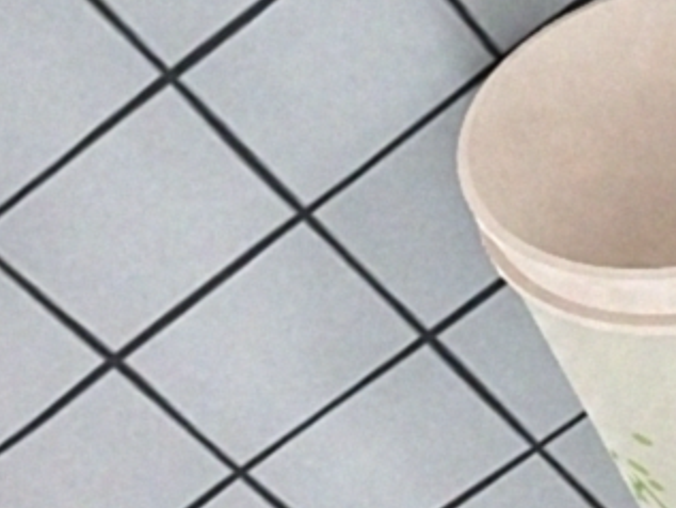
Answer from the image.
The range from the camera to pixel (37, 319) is 34.9 centimetres.
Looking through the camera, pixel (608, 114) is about 33.6 centimetres away.
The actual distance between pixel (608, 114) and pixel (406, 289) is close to 5.2 centimetres.
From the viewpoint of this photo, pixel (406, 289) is 35.6 centimetres away.
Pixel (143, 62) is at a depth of 32.3 centimetres.
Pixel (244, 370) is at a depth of 36.2 centimetres.
